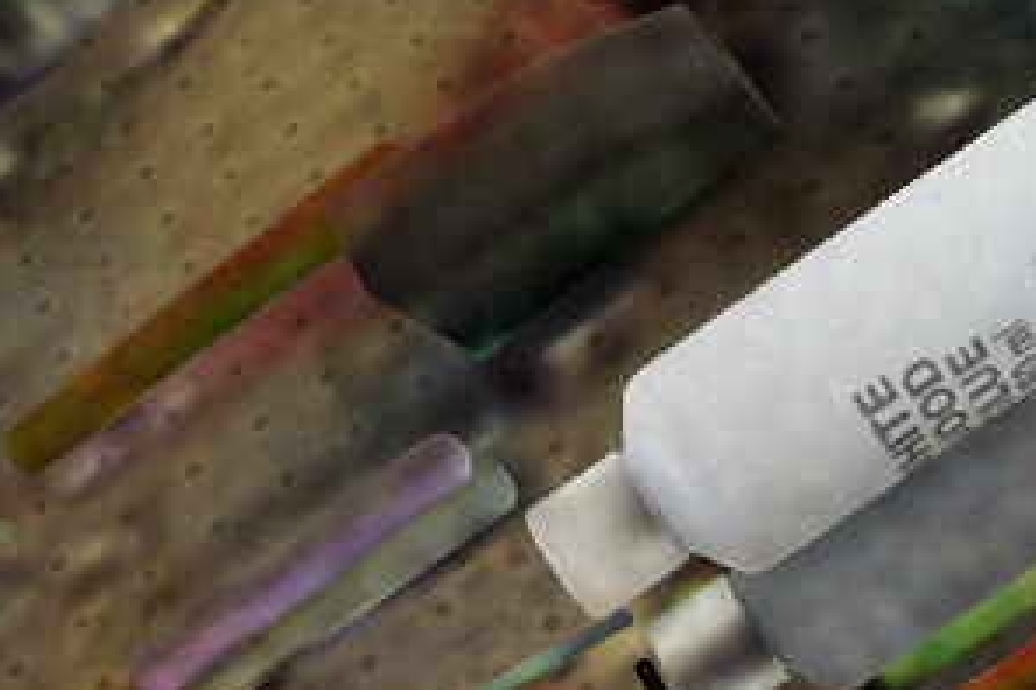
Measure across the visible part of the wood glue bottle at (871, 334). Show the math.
Physical size ≈ 5.0 cm
Endpoints: (813, 248), (948, 447)
Apparent size = √((948 - 813)² + (447 - 248)²) = 240 px
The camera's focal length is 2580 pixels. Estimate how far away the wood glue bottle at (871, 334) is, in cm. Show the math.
Distance from the camera = focal length · physical size / apparent size = 2580 · 5.0 / 240 = 53.8 cm
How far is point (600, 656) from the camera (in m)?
0.69
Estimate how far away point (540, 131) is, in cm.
70.0
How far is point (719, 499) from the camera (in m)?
0.53
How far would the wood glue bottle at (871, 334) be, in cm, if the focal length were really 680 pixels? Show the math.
Distance from the camera = focal length · physical size / apparent size = 680 · 5.0 / 240 = 14.2 cm
